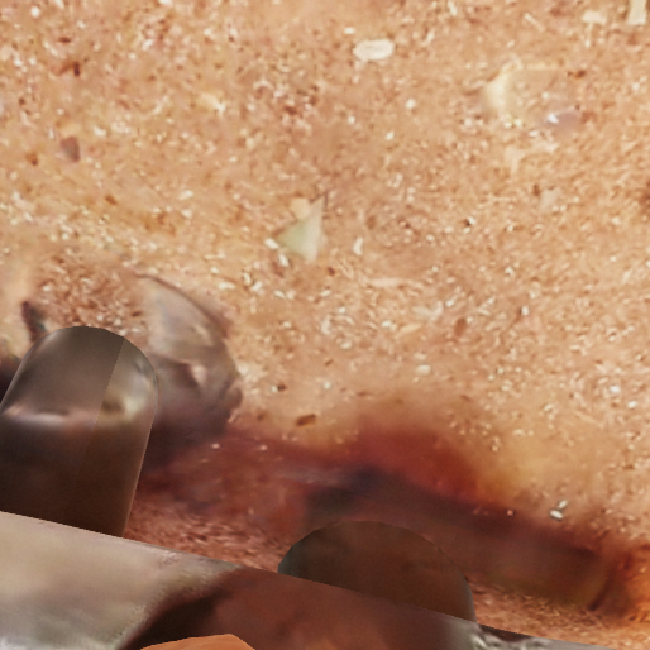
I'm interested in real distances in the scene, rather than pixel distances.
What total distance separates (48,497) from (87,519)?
0.02 meters

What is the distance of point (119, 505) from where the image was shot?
0.52 meters

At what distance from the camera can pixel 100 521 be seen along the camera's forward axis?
492mm

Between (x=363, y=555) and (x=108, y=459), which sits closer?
(x=108, y=459)

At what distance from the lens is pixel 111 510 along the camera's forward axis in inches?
19.97

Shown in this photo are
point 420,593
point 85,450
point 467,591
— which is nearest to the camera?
point 85,450

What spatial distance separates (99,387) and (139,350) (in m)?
0.06

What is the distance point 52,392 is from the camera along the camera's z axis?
0.55 m

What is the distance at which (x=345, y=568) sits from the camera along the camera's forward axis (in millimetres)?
644

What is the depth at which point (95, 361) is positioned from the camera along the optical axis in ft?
1.92

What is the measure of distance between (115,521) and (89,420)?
6.6 centimetres

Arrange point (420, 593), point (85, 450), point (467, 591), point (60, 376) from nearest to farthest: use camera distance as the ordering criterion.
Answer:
point (85, 450)
point (60, 376)
point (420, 593)
point (467, 591)

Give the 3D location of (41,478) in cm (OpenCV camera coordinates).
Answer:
(-15.6, 8.4, 48.4)

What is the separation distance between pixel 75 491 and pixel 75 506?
0.033 feet

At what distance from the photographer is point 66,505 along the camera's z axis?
47.7 cm

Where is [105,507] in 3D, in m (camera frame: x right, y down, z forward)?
(-0.125, 0.104, 0.502)

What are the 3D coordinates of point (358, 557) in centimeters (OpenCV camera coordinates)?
(2.5, 17.1, 65.2)

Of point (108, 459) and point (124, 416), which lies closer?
point (108, 459)

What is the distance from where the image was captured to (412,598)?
62.1 cm

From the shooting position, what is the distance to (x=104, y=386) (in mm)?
568

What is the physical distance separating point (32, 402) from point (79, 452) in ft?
0.18

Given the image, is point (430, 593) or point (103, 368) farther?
point (430, 593)

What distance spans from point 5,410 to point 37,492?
91mm
